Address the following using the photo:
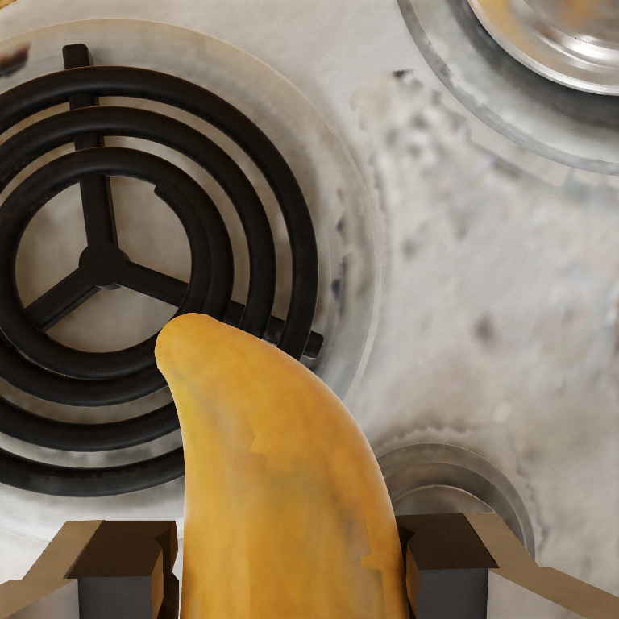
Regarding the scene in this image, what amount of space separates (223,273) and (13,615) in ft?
0.283

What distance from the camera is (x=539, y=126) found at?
0.156m

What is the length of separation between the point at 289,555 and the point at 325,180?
4.02 inches

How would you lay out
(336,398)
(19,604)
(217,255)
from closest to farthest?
(19,604)
(336,398)
(217,255)

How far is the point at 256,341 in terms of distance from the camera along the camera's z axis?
86mm

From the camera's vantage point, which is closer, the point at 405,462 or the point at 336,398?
the point at 336,398

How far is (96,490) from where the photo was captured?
13.2 cm

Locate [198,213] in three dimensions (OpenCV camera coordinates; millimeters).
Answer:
(-25, -22, 139)

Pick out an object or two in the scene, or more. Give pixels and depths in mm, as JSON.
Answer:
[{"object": "yellow banana", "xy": [260, 539], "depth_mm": 69}]

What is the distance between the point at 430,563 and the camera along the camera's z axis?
7.2cm

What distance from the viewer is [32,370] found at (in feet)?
0.439

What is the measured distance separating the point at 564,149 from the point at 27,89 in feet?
0.431

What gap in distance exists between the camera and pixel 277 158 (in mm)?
141

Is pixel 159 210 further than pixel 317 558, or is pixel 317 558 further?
pixel 159 210

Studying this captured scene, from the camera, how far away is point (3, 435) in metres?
0.144

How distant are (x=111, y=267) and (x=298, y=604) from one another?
94 millimetres

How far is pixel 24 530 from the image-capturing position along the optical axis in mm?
140

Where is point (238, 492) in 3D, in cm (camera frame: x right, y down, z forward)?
(-0.8, 2.1, 7.1)
